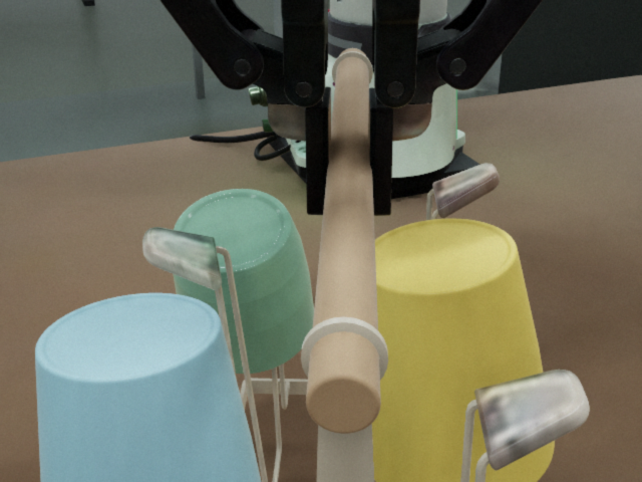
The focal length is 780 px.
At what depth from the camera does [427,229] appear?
0.921 feet

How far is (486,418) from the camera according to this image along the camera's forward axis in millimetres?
209

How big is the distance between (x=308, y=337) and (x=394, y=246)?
0.120m

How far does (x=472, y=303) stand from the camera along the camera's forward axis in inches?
9.52

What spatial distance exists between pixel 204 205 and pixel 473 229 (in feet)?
0.448

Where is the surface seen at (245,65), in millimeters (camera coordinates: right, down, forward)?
(-22, -51, 226)

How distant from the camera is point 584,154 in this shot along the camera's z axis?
2.811ft

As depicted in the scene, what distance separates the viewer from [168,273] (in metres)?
0.630

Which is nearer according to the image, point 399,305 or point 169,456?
point 169,456

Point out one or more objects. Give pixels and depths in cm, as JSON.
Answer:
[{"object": "white wire cup rack", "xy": [339, 387], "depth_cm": 14.5}]

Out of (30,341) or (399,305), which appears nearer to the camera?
(399,305)

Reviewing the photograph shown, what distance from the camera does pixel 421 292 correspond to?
24.2 centimetres

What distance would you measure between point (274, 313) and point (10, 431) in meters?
0.222

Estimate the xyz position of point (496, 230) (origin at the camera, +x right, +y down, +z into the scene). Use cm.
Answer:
(6.1, -0.4, 27.1)

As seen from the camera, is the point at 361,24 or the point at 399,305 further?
the point at 361,24

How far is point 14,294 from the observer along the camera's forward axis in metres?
0.603

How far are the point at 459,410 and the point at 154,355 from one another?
0.335 feet

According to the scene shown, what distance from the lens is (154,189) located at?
0.781m
